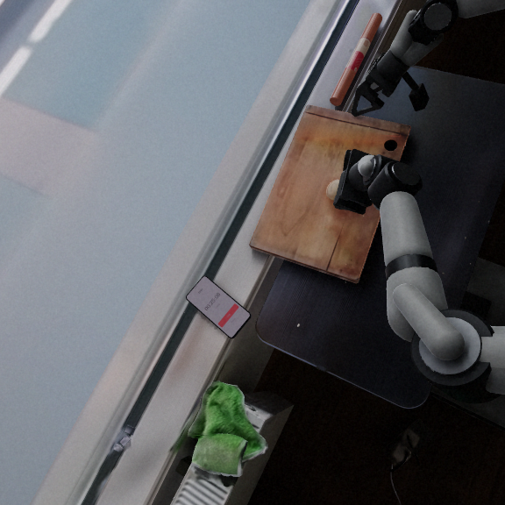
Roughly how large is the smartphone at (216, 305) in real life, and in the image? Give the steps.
True span ≈ 15.5 cm
Edges: (193, 286), (242, 327)
Span in the image = √((242 − 193)² + (327 − 286)²) = 64 px
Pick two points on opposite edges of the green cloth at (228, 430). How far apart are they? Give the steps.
True span ≈ 16.1 cm
Edges: (195, 418), (268, 446)
Span in the image = √((268 − 195)² + (446 − 418)²) = 78 px
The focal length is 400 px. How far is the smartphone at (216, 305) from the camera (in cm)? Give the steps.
Distance = focal length × true span / span in the image = 400 × 15.5 / 64 = 96.9 cm
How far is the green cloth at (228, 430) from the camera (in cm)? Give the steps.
Distance = focal length × true span / span in the image = 400 × 16.1 / 78 = 82.6 cm
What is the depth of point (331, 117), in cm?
99.5
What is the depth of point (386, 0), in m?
1.111
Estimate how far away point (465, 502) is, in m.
1.287
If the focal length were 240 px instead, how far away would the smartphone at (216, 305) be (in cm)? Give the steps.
Distance = focal length × true span / span in the image = 240 × 15.5 / 64 = 58.1 cm
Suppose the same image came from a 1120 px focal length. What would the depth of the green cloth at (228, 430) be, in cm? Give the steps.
Distance = focal length × true span / span in the image = 1120 × 16.1 / 78 = 231.2 cm
